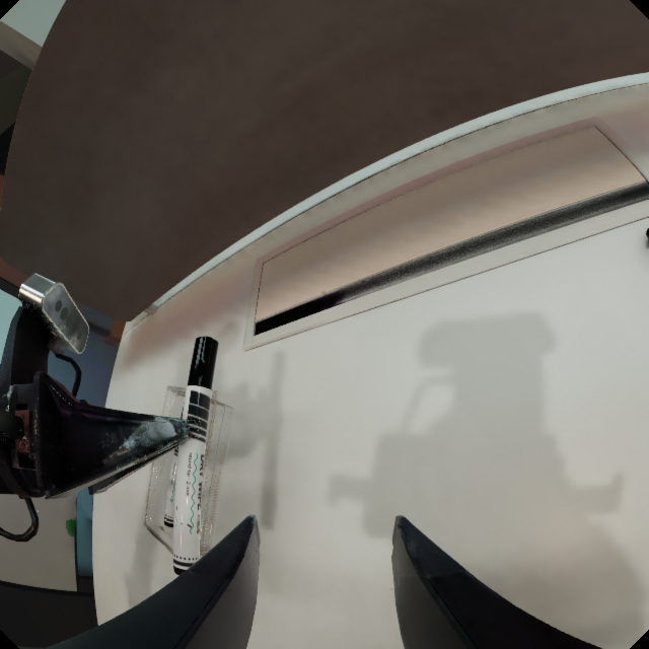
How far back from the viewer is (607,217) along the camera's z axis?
0.430 feet

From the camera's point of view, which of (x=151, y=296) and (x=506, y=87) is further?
(x=151, y=296)

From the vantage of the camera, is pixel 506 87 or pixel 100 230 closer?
pixel 506 87

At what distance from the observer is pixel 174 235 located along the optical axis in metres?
0.343

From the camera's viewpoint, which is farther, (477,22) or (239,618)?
(477,22)

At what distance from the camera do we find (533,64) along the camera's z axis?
0.145 m

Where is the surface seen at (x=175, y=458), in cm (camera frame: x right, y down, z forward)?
(-15.4, 13.9, 27.1)

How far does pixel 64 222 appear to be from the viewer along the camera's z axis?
293mm

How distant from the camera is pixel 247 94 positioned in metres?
0.197

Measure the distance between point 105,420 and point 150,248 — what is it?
30.2 cm

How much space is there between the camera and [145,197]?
28.4cm

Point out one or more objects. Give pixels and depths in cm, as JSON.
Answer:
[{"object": "whiteboard marker", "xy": [200, 400], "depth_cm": 15.9}]

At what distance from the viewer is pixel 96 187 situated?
0.258 metres

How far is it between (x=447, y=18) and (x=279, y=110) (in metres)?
0.158

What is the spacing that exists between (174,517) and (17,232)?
48.8 centimetres

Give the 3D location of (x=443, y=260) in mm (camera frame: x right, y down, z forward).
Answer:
(84, -46, 203)

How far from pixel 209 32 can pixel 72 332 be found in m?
0.240

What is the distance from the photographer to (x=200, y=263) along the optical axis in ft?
1.292
